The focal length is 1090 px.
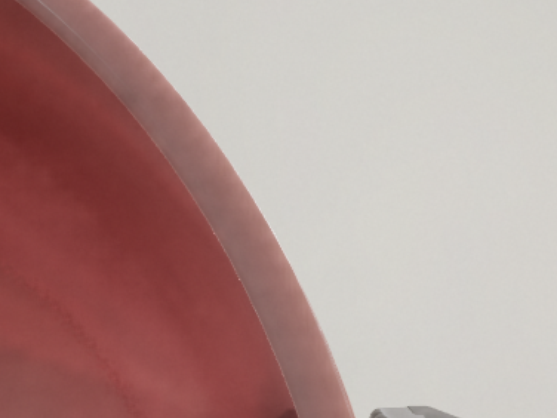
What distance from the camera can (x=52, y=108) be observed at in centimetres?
10.4

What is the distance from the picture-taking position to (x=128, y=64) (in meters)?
0.071

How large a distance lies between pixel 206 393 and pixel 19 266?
0.028 m

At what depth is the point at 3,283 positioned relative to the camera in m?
0.126

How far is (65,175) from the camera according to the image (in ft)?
0.371

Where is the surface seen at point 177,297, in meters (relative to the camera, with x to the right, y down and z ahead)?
(-0.010, 0.009, 0.111)

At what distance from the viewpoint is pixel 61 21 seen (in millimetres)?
72

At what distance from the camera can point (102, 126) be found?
0.098 metres

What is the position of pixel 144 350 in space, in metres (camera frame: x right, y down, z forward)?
(-0.014, 0.015, 0.118)

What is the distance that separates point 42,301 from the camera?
0.407 feet

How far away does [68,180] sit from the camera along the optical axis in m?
0.113

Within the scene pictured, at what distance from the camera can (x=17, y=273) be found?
125mm

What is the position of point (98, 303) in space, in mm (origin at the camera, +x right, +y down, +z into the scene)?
(-20, 10, 120)

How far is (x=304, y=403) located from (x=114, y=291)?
57mm

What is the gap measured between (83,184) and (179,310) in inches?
0.64
